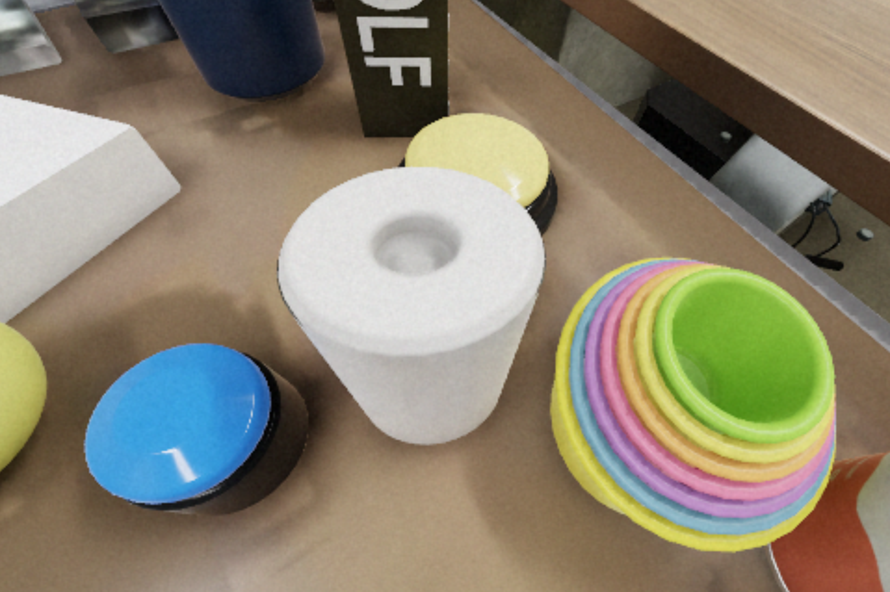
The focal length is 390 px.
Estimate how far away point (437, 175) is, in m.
0.091
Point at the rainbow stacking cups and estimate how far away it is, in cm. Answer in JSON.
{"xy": [560, 394], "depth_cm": 11.8}
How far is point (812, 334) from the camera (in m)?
0.106
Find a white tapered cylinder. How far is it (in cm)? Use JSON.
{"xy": [469, 283], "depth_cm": 7.6}
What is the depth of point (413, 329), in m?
0.070
